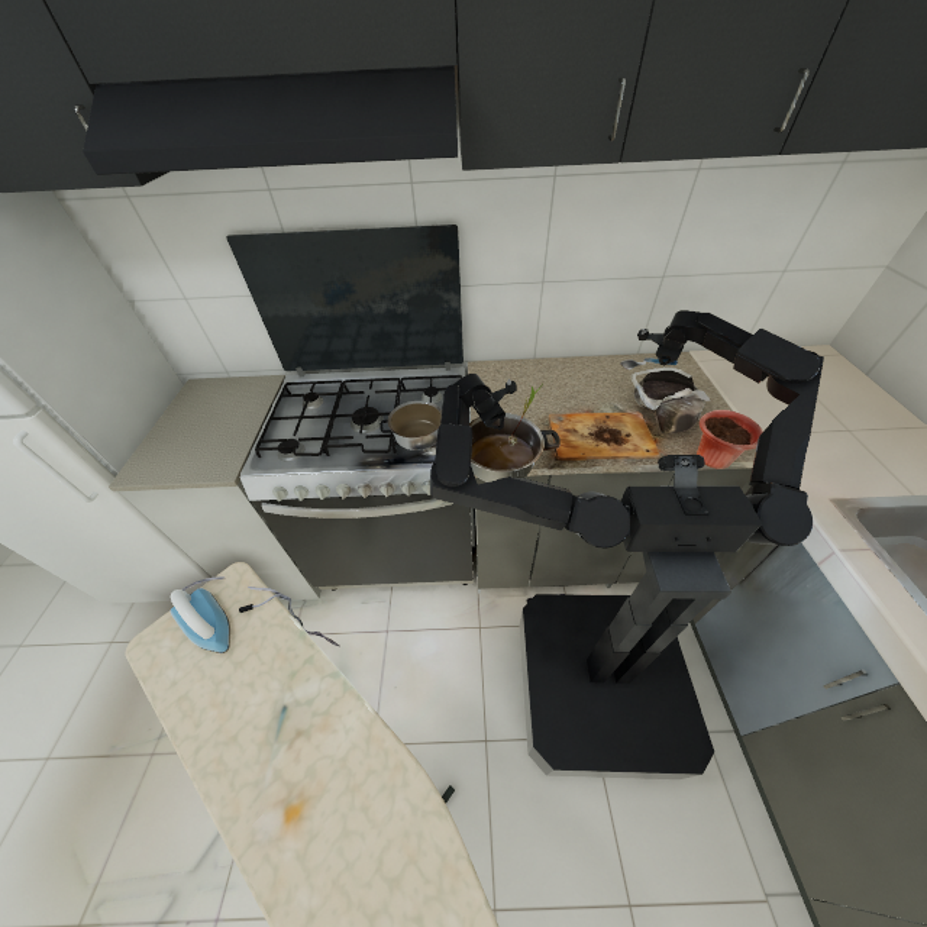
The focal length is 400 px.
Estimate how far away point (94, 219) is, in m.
1.257
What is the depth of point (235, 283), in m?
1.414
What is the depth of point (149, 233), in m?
1.291
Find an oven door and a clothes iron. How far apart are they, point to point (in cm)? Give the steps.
Oven door: at (323, 536), depth ≈ 154.0 cm
Clothes iron: at (190, 609), depth ≈ 99.7 cm
Offset in the image plane ≈ 16.6 cm
Depth offset = 154.0 − 99.7 = 54.3 cm
Total distance = √(offset in the image plane² + depth offset²) = √(16.6² + 54.3²) = 56.8 cm
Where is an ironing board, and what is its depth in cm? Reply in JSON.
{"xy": [310, 785], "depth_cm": 85.4}
